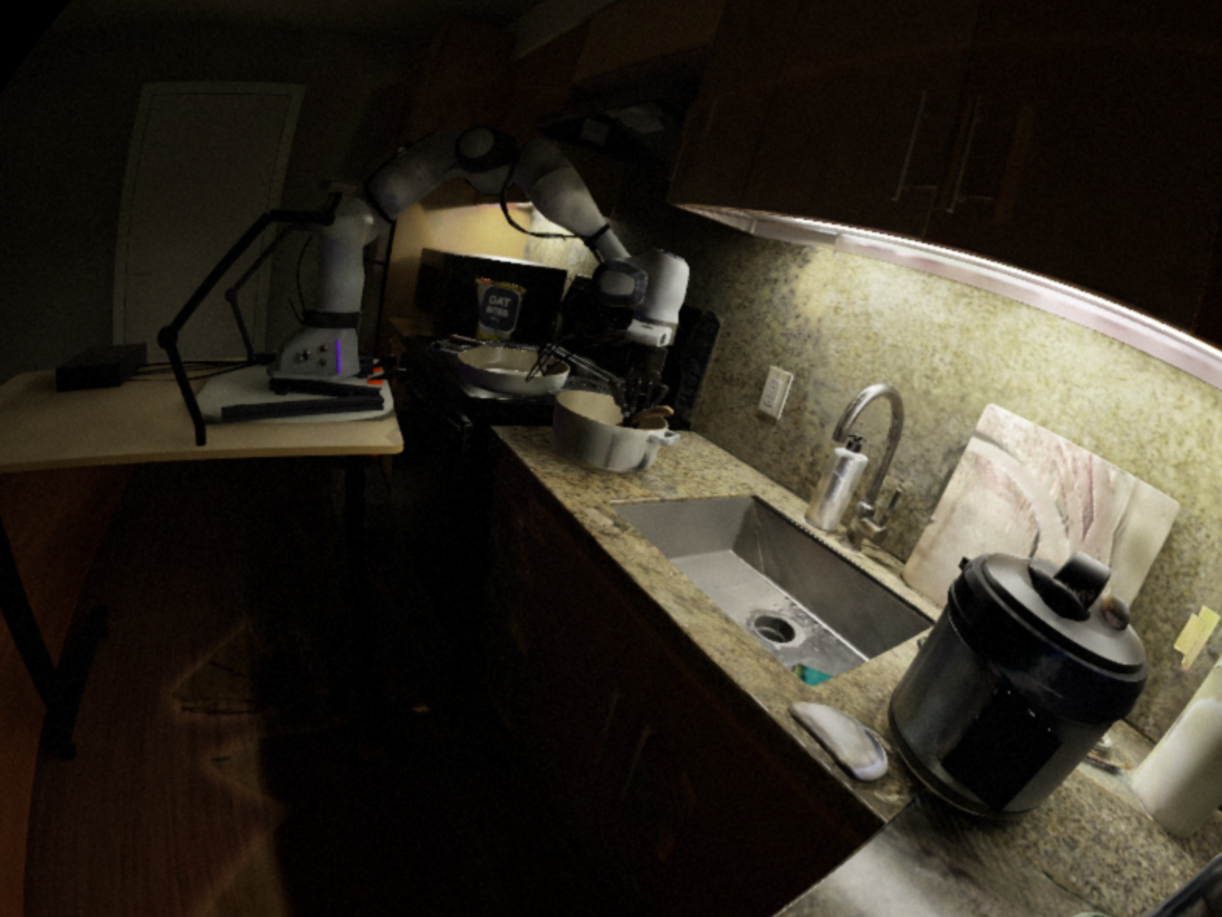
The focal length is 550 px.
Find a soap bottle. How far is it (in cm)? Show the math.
Pixel: (837, 480)
Endpoints: (817, 529), (859, 435)
Span in pixels = sqrt((859 - 817)^2 + (529 - 435)^2) = 103 px
Real span: about 21.4 cm
Depth = focal length * real span / span in pixels = 550 * 21.4 / 103 = 114.3 cm
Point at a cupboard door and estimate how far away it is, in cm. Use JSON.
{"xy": [742, 68], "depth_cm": 90.6}
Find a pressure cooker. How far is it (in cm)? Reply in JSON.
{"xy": [992, 707], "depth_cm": 45.1}
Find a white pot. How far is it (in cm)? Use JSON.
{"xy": [587, 414], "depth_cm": 125.2}
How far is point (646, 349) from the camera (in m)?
1.00
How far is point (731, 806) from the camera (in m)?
0.71
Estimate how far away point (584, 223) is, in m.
0.99
